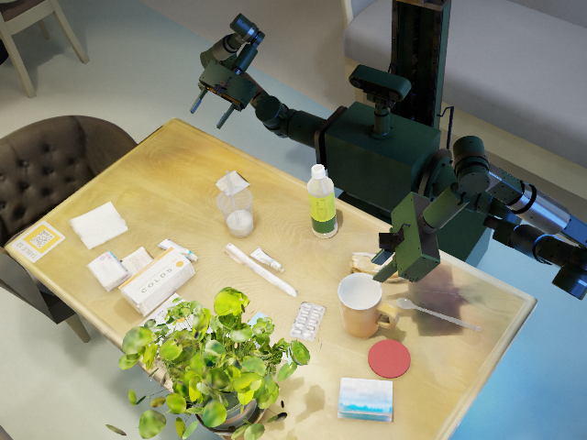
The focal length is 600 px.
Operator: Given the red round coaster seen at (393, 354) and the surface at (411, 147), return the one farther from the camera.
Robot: surface at (411, 147)
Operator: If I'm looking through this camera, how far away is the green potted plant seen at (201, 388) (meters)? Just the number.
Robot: 0.96
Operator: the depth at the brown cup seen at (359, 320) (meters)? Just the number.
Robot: 1.22
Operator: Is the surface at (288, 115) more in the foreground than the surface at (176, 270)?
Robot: Nope.
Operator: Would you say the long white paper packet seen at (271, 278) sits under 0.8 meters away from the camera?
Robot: Nope.
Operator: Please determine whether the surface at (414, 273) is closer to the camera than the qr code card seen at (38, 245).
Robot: Yep.
